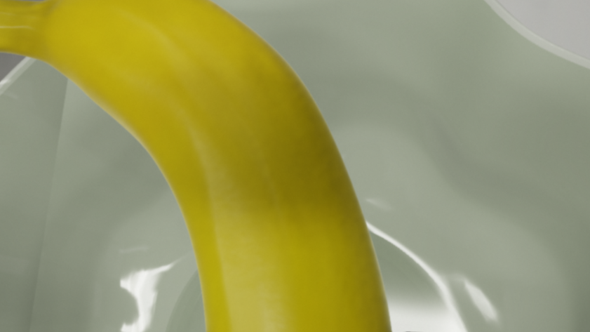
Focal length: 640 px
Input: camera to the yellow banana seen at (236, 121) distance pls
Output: About 4.4 inches.
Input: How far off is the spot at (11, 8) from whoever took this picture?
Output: About 5.2 inches.
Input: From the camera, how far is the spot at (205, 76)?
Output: About 4.5 inches.
